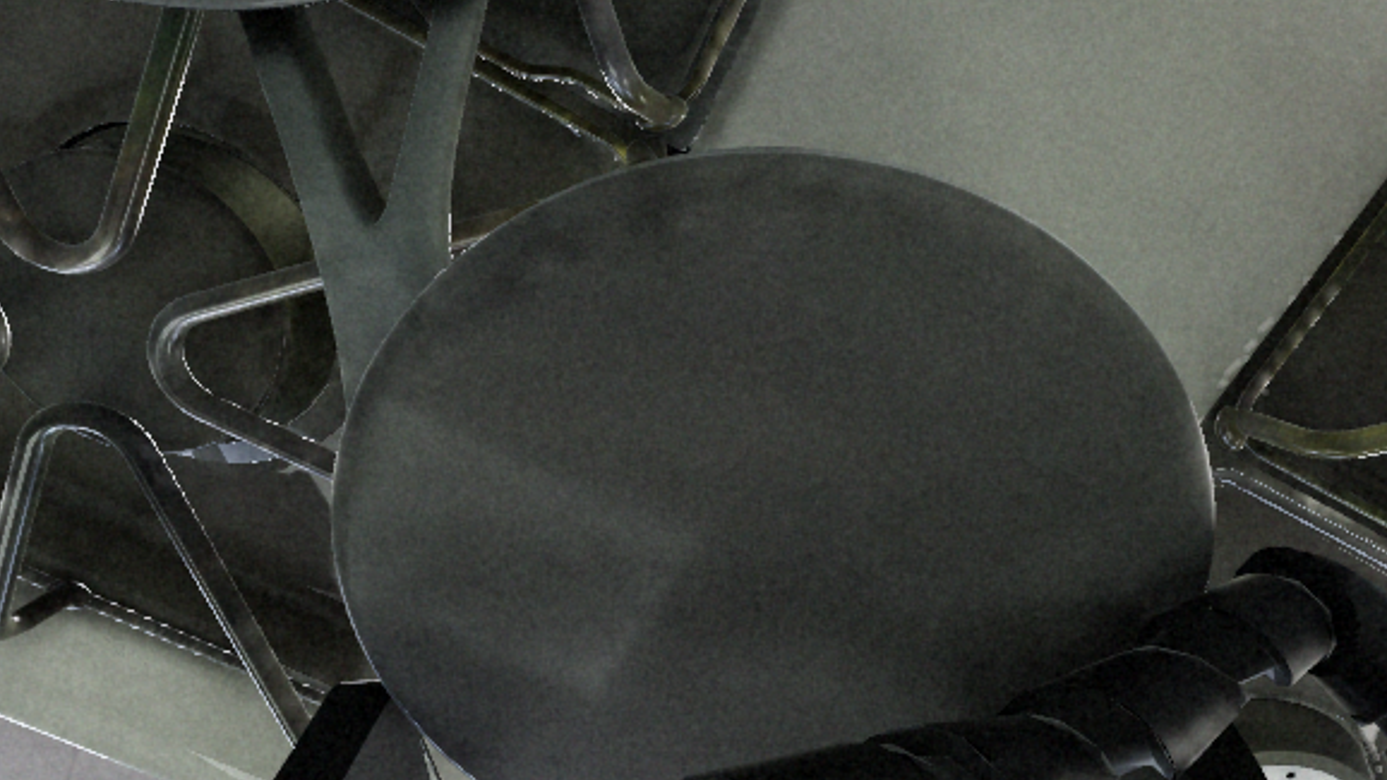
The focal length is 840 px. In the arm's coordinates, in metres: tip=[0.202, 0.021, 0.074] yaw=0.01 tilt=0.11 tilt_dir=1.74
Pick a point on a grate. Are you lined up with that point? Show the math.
Grate: at (116, 224)
Going straight down, the gripper lands at: (802, 340)
Offset right in the picture ≈ -0.161 m
Offset up in the picture ≈ 0.039 m
Picture right, in the arm's axes = (cos(yaw), sin(yaw)) = (cos(0.01), sin(0.01)) = (1.000, 0.010)
Picture up, in the arm's axes = (-sin(yaw), cos(yaw)) = (-0.010, 1.000)
Move = offset right × picture right + offset up × picture up = -0.161 × (1.000, 0.010) + 0.039 × (-0.010, 1.000) = (-0.161, 0.037) m
Goal = tip + move = (0.202, 0.021) + (-0.161, 0.037) = (0.041, 0.058) m
Length of the move = √((-0.161)² + 0.037²) = 0.165 m
Lined up (within 0.02 m)? 0.165 ≥ 0.02, so no
